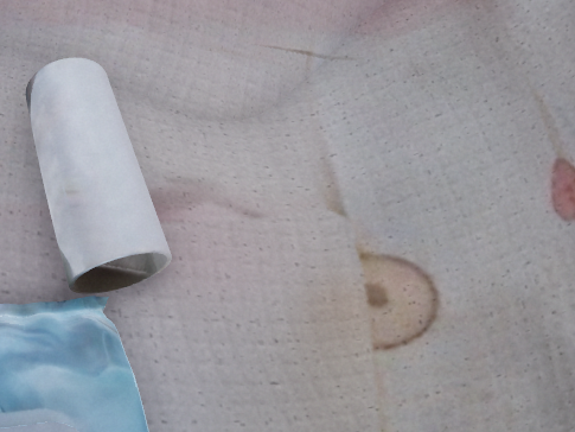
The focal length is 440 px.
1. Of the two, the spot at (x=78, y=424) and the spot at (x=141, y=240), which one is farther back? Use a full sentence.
Depth comparison of the spot at (x=78, y=424) and the spot at (x=141, y=240): the farther is the spot at (x=141, y=240).
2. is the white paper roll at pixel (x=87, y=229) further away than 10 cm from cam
Yes
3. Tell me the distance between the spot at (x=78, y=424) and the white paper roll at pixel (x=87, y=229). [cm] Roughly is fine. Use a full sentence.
Measured point to point, the spot at (x=78, y=424) and the white paper roll at pixel (x=87, y=229) are 7 cm apart.
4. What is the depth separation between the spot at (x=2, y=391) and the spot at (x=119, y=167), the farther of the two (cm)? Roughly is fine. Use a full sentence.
The spot at (x=119, y=167) is more remote from the camera than the spot at (x=2, y=391) by 6 cm.
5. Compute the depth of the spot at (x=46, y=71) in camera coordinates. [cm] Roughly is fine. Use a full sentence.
The spot at (x=46, y=71) is at a depth of 17 cm.
